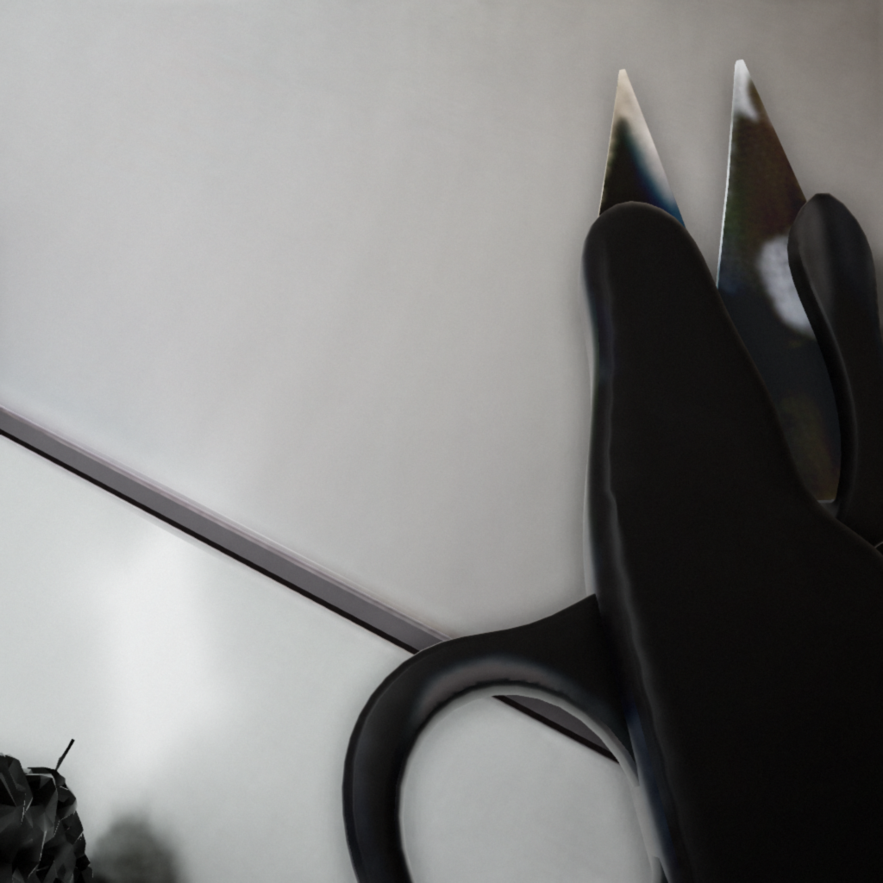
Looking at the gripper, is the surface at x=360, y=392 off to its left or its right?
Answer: left
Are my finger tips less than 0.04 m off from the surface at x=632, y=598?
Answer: yes
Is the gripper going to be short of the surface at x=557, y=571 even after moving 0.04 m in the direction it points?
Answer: no
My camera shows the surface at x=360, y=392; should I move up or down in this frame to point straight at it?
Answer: up
